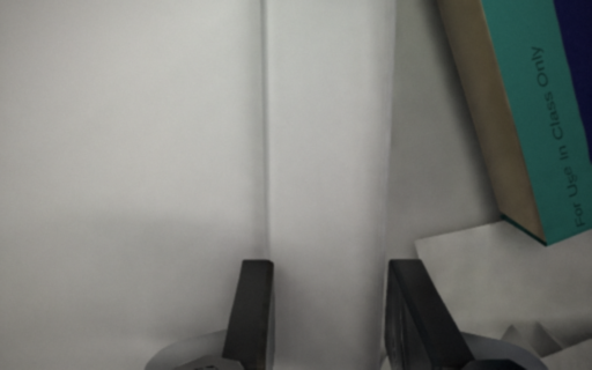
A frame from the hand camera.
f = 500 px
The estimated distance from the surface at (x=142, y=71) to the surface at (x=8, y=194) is 4 cm.
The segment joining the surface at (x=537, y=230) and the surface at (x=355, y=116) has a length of 15 cm.
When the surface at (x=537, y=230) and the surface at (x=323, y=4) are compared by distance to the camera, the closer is the surface at (x=323, y=4).
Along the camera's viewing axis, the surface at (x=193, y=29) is 10 cm out.
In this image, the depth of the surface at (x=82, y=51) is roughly 10 cm.
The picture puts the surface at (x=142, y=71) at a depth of 10 cm.
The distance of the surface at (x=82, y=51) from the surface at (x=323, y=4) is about 5 cm.
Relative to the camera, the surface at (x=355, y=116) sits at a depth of 10 cm.
